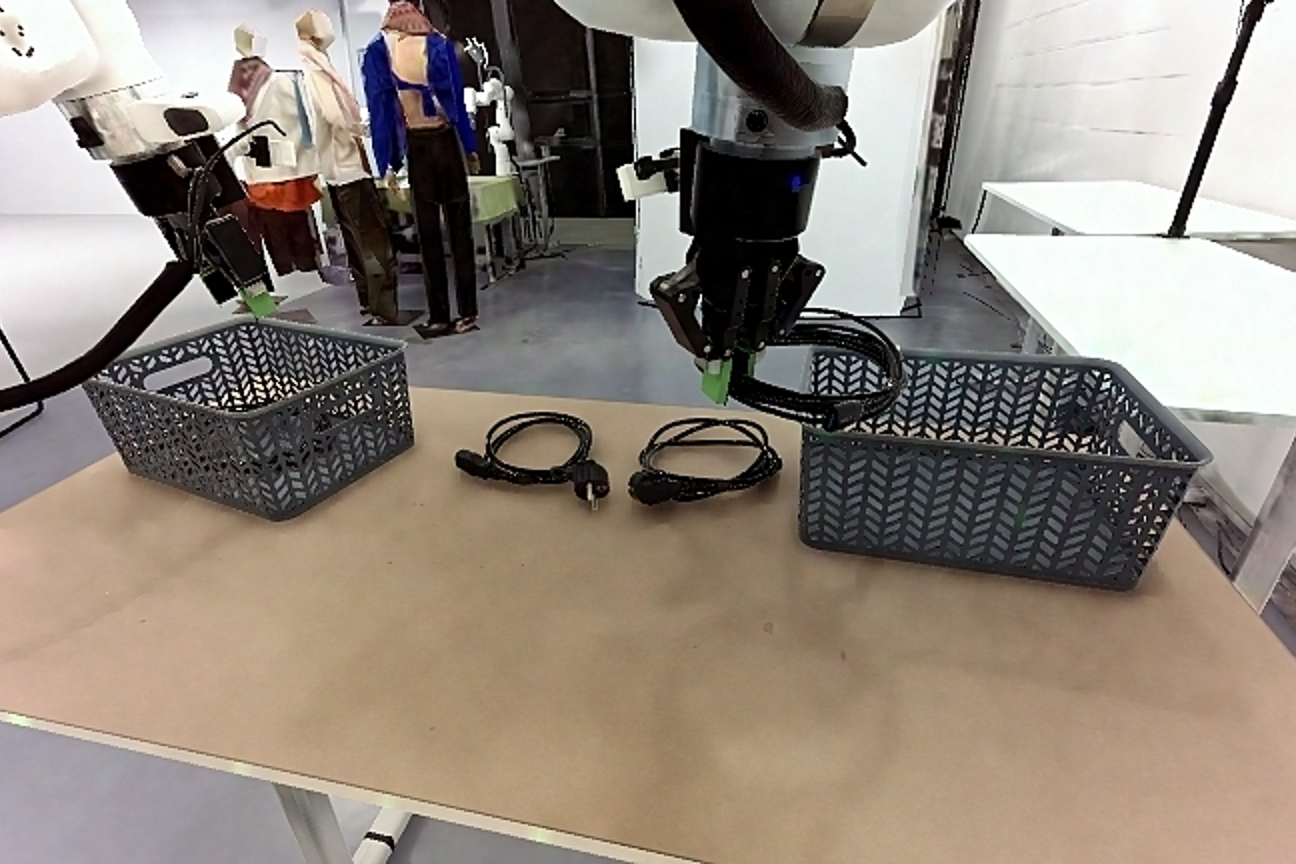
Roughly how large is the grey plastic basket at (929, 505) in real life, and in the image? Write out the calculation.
True size ≈ 30.4 cm
Edges: (802, 431), (1189, 486)
Size in the image = sqrt((1189 - 802)^2 + (486 - 431)^2) = 391 px
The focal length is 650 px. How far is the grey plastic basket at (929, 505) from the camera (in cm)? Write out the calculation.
Distance from the camera = focal length * true size / size in the image = 650 * 30.4 / 391 = 50.5 cm
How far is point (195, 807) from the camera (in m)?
1.351
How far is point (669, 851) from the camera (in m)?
0.372
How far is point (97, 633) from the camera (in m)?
0.541
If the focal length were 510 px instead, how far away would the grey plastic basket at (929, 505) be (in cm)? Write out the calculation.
Distance from the camera = focal length * true size / size in the image = 510 * 30.4 / 391 = 39.7 cm
